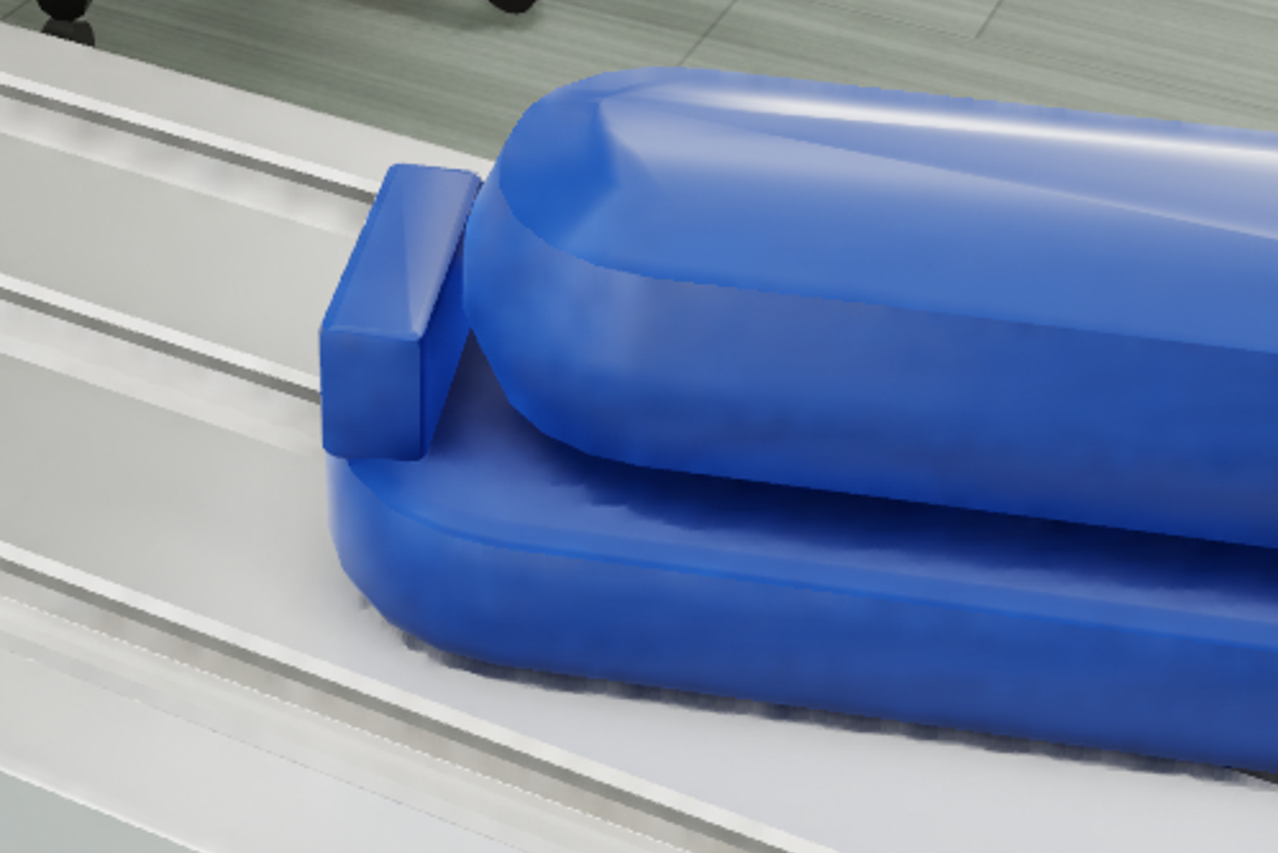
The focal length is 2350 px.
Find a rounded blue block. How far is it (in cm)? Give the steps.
Location: (1066, 516)
Edges: (1037, 739), (1123, 115)
Size in pixels = √((1123 − 1037)² + (739 − 115)²) = 630 px
True size ≈ 4.5 cm
Distance from the camera = focal length × true size ÷ size in pixels = 2350 × 4.5 ÷ 630 = 16.8 cm
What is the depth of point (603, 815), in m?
0.171
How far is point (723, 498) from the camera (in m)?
0.170
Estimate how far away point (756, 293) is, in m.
0.156
